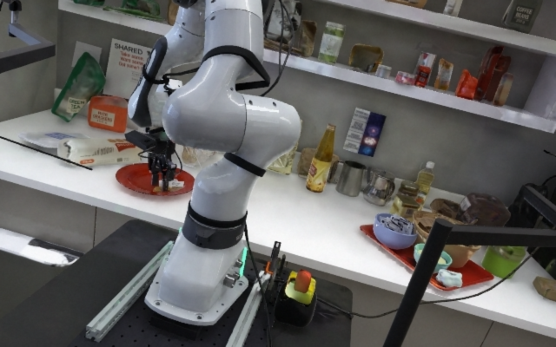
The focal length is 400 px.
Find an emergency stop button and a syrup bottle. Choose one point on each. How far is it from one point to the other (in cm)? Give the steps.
Emergency stop button: pixel (306, 284), depth ≈ 79.3 cm
Syrup bottle: pixel (318, 166), depth ≈ 155.5 cm
Gap across the image ≈ 26.5 cm
Depth gap = 155.5 − 79.3 = 76.2 cm
Straight-line distance = √(gap across the image² + depth gap²) = √(26.5² + 76.2²) = 80.7 cm
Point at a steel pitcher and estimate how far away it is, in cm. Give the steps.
Location: (349, 180)
Edges: (343, 195), (353, 160)
Apparent size = √((353 − 343)² + (195 − 160)²) = 36 px
Actual size ≈ 15.6 cm
Depth = focal length × actual size ÷ apparent size = 400 × 15.6 ÷ 36 = 173.3 cm
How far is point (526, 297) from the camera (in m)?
1.20
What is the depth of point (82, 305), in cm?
75.6
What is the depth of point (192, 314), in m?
0.72
